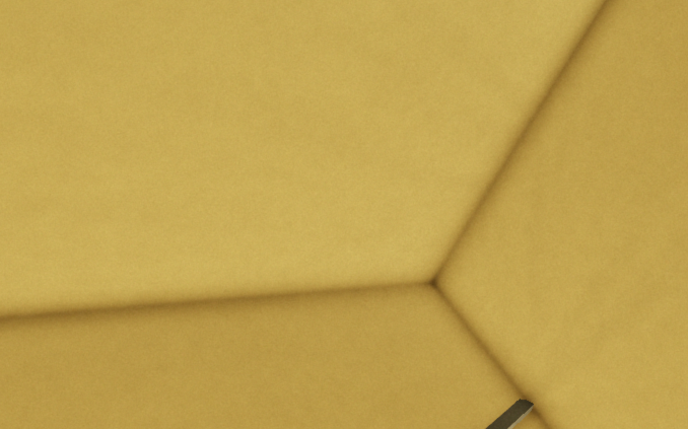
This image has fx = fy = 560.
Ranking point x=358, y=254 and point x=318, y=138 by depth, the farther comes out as point x=358, y=254.
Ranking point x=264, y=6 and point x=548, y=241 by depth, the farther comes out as point x=548, y=241.
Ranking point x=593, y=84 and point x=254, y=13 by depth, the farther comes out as point x=593, y=84.
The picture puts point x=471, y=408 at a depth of 12 inches.
